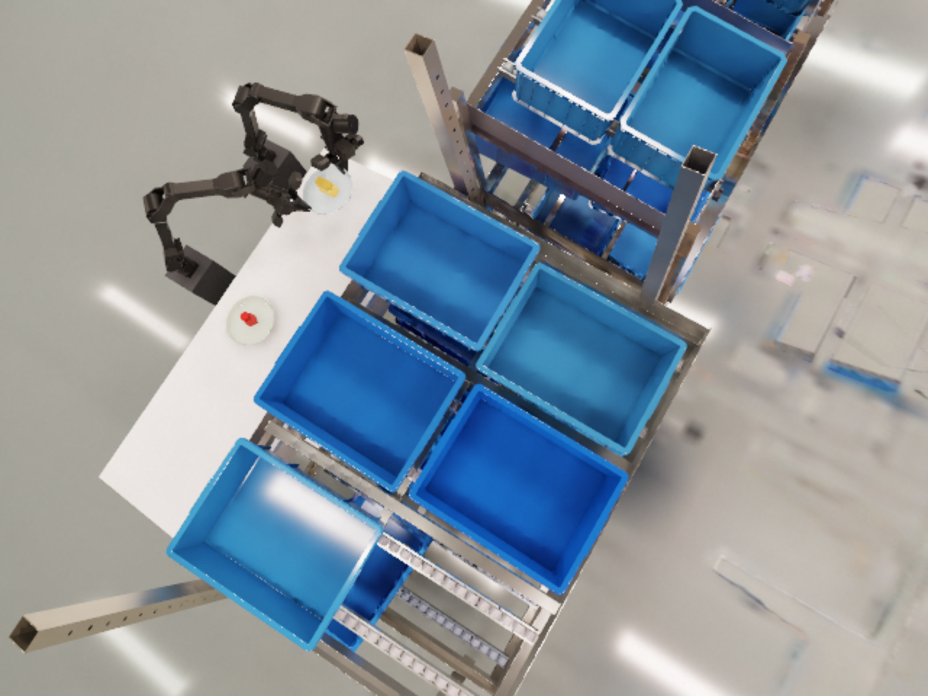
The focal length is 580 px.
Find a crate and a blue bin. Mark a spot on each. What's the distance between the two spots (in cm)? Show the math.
Crate: at (698, 105), depth ≈ 167.1 cm
Blue bin: at (347, 406), depth ≈ 176.5 cm
Gap in the image plane ≈ 135.0 cm
Depth gap = 176.5 - 167.1 = 9.4 cm
Distance = √(gap in the image plane² + depth gap²) = √(135.0² + 9.4²) = 135.3 cm
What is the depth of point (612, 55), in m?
1.688
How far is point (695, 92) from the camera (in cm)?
167.7
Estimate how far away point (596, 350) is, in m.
1.759
